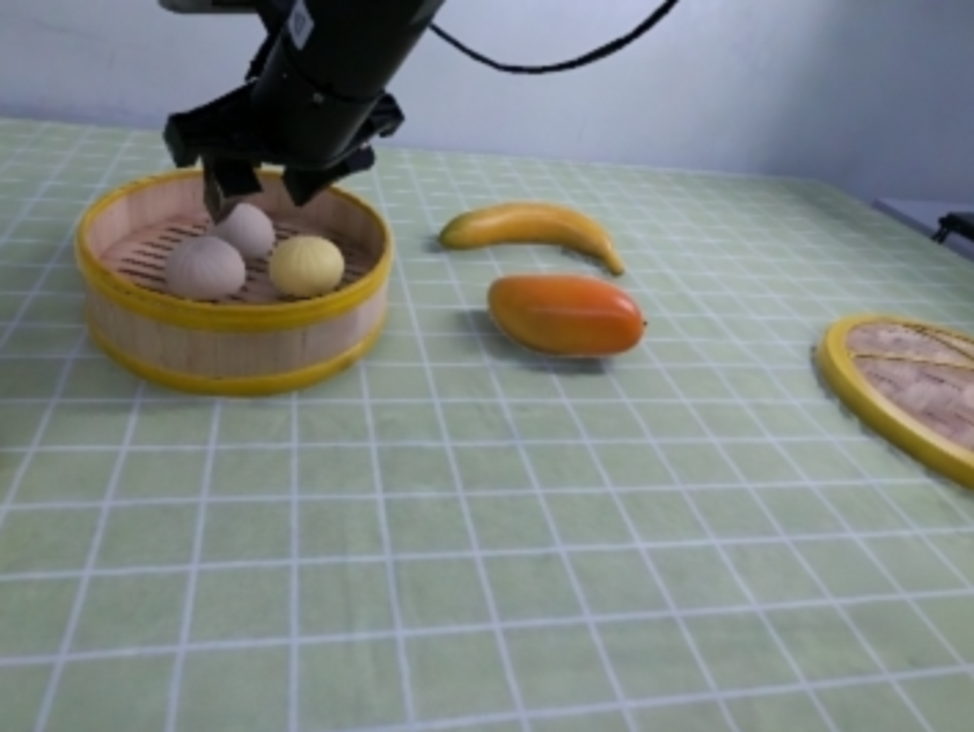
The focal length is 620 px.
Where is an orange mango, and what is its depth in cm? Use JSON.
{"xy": [581, 306], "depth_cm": 45.8}
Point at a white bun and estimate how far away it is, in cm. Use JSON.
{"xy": [215, 268], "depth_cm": 41.8}
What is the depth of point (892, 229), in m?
0.836
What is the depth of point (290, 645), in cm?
27.5
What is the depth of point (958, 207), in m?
1.055
